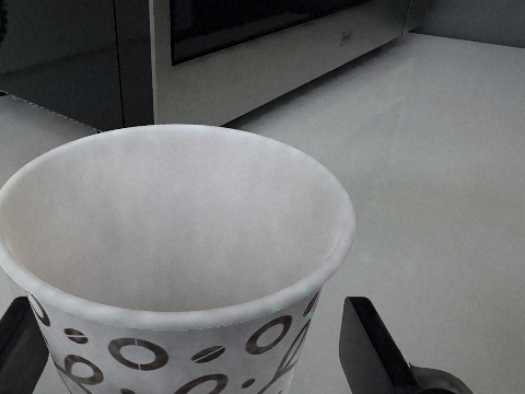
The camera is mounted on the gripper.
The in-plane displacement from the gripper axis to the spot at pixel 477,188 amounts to 21 cm to the right and 3 cm down.
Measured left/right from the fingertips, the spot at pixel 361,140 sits 15 cm to the right.
